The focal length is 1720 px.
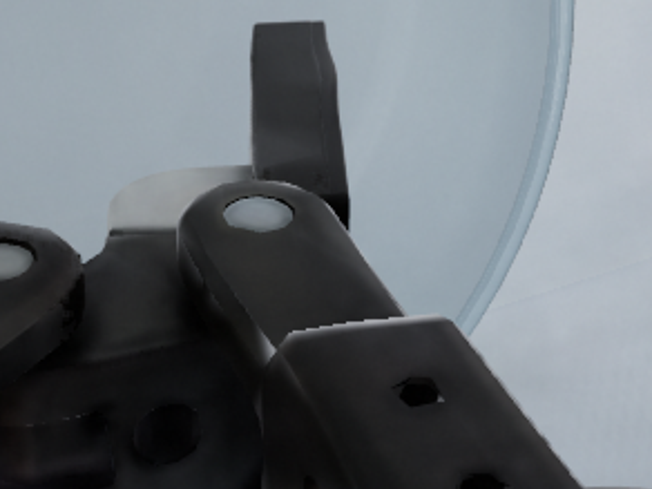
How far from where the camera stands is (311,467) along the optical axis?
0.100 meters

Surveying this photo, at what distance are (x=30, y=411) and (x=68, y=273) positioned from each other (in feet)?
0.033

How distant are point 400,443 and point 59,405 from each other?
0.034m

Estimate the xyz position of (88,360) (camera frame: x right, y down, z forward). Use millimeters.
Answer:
(-16, 8, 118)

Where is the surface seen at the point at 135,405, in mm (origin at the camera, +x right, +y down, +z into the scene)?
(-14, 11, 121)

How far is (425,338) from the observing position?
0.336ft

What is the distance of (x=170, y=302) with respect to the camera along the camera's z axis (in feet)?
0.407

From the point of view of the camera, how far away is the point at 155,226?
0.132m

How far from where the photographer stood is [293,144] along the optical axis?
0.141 metres

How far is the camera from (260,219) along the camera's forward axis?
0.403 feet

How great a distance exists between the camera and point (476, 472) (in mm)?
91

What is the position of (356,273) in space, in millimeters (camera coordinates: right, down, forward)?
(2, 2, 117)

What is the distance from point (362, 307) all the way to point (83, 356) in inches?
0.79

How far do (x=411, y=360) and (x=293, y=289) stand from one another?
0.016m

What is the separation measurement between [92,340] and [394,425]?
0.032 m

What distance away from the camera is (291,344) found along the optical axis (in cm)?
10.2

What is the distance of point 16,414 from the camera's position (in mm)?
117
